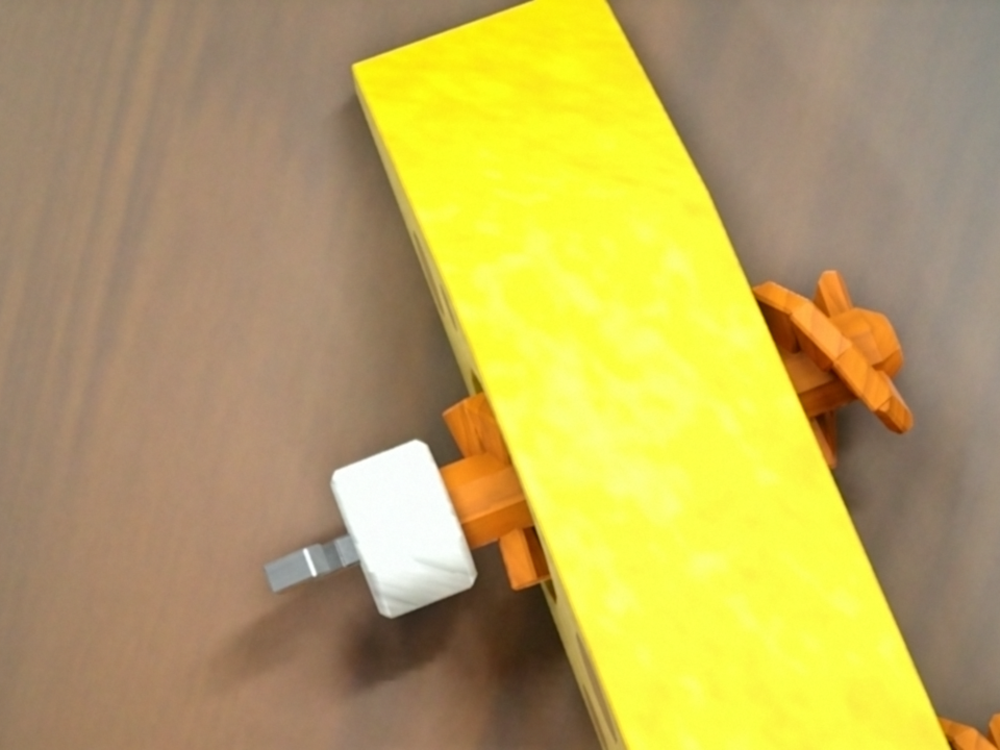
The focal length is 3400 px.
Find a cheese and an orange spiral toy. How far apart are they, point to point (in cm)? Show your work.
Cheese: pixel (570, 224), depth ~ 39.1 cm
Orange spiral toy: pixel (408, 565), depth ~ 38.9 cm
Offset across the image ~ 4.3 cm
Depth offset = 39.1 - 38.9 = 0.2 cm
Distance = sqrt(offset across the image**2 + depth offset**2) = sqrt(4.3**2 + 0.2**2) = 4.3 cm
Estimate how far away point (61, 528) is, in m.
0.417
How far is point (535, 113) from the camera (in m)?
0.406
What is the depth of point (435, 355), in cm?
42.1
